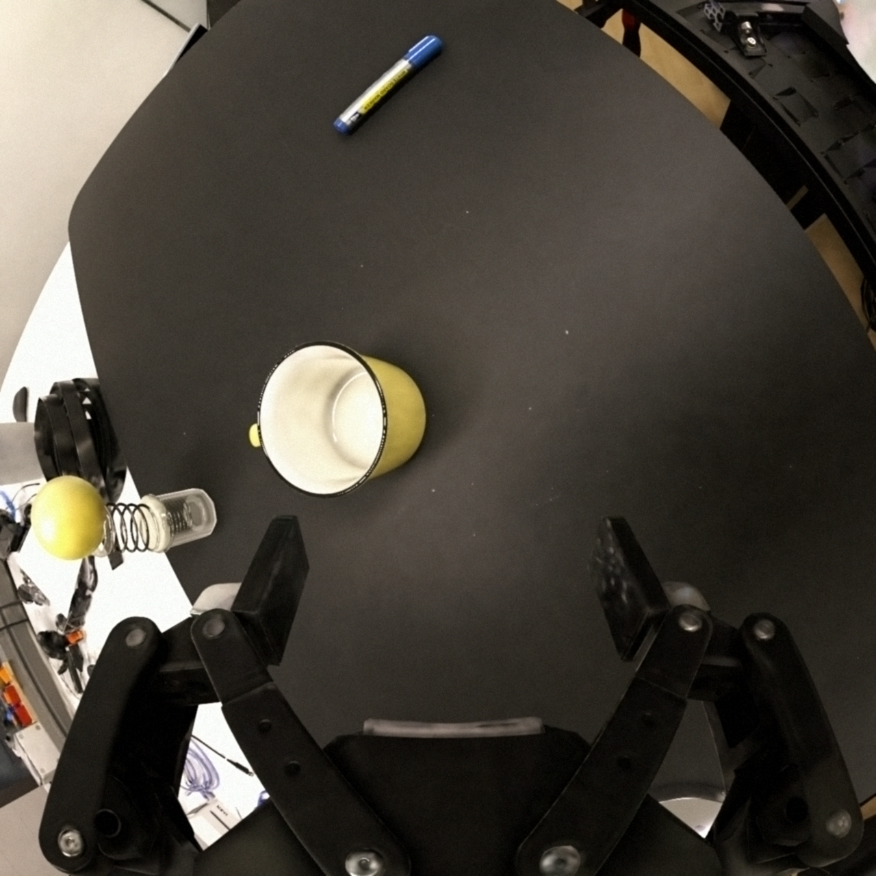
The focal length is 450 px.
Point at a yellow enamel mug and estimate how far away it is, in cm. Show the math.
Pixel: (329, 447)
Opposite edges: (260, 394), (412, 455)
Size in pixels = √((412 - 260)² + (455 - 394)²) = 164 px
Real size ≈ 11.2 cm
Depth = focal length · real size / size in pixels = 450 · 11.2 / 164 = 30.7 cm
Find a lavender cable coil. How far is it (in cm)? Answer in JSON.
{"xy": [197, 788], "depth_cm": 51.9}
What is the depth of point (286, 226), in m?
0.363
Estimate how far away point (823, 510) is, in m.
0.239
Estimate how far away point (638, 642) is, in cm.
9.2
